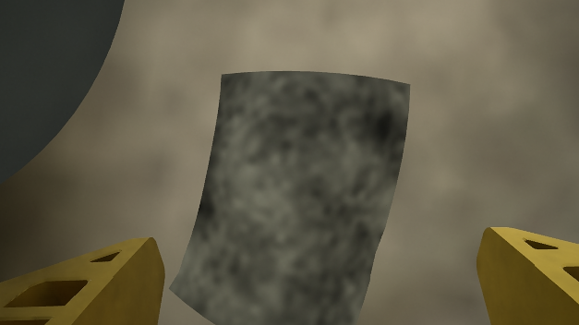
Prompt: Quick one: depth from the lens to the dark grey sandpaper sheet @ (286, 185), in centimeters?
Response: 10.2 centimeters

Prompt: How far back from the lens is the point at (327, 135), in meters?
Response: 0.100 meters

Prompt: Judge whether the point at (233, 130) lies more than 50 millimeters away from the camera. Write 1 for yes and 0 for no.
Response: 1

